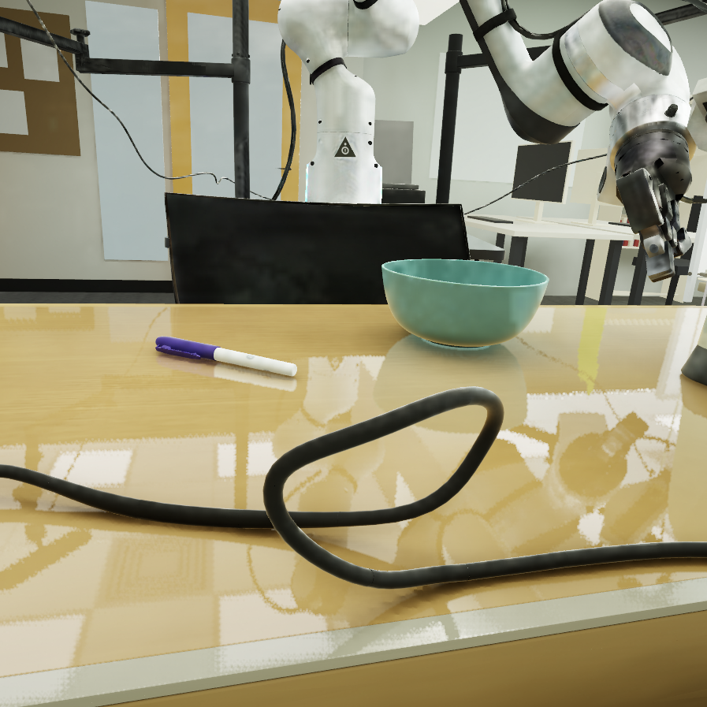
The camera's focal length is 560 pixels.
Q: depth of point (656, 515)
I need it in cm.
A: Approximately 28.8 cm.
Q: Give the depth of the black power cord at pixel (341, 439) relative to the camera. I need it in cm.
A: Approximately 16.5 cm.
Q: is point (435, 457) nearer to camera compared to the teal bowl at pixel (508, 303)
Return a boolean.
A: True
